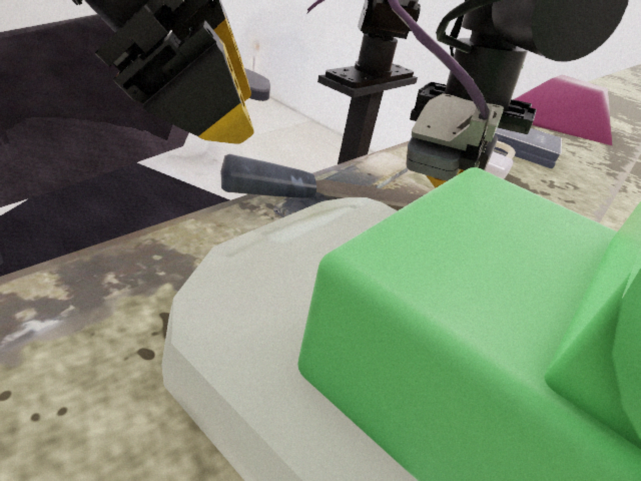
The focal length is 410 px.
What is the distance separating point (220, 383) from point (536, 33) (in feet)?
0.867

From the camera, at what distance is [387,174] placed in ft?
1.395

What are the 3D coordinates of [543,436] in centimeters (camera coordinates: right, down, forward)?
(6.0, 5.3, 11.0)

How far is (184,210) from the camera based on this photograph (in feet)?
3.317

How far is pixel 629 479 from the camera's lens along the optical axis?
100 mm

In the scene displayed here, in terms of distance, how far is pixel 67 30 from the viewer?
3.602 feet

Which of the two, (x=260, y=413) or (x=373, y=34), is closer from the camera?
(x=260, y=413)

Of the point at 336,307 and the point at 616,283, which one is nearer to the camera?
the point at 616,283

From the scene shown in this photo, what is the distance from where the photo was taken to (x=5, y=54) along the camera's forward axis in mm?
1031

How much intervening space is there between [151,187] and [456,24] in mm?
914

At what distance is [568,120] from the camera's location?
0.668m

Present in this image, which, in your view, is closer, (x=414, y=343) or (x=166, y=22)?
(x=414, y=343)

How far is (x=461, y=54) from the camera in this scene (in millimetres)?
336

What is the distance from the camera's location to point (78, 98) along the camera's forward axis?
1059mm

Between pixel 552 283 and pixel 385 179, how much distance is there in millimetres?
273

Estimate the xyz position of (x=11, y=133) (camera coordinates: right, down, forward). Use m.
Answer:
(-0.741, -0.256, 0.974)

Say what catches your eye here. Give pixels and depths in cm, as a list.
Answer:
- metal file (260,172): 34.2 cm
- magenta container (577,114): 66.7 cm

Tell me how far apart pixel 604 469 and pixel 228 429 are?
0.133m
